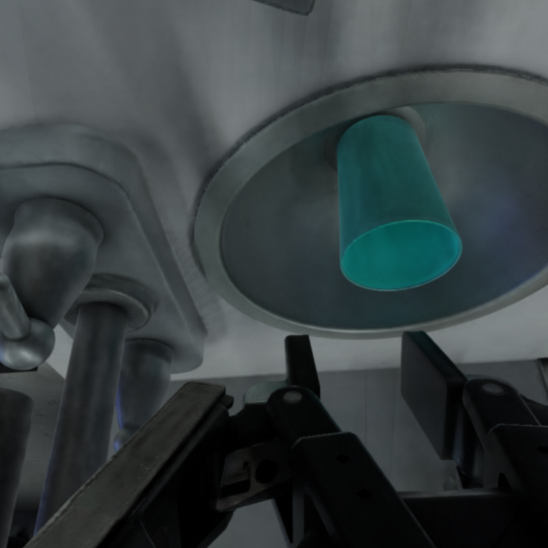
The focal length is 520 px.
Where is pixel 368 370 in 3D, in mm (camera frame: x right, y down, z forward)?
(58, 60, 321)

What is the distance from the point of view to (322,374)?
0.32 meters

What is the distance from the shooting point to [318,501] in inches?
3.26

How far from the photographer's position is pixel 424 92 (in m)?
0.15

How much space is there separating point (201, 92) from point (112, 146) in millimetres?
34

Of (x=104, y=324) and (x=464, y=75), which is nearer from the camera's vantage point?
(x=464, y=75)

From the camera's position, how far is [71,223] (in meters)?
0.16

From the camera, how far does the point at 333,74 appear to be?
14.7 cm

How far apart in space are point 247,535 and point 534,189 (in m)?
0.22

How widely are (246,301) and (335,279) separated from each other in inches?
2.35

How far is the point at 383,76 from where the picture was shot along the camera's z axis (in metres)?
0.15

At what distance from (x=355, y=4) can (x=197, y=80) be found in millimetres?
48

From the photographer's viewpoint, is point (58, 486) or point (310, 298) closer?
point (58, 486)

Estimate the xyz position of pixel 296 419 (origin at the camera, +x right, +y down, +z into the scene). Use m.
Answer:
(0.005, 0.030, 0.108)

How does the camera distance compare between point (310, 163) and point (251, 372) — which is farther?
point (251, 372)

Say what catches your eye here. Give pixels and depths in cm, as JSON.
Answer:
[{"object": "faucet handle", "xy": [14, 296], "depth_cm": 13.0}, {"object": "turquoise cup", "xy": [419, 227], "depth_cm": 23.7}]

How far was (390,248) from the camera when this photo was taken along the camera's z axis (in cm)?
24.0

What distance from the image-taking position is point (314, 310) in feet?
0.89
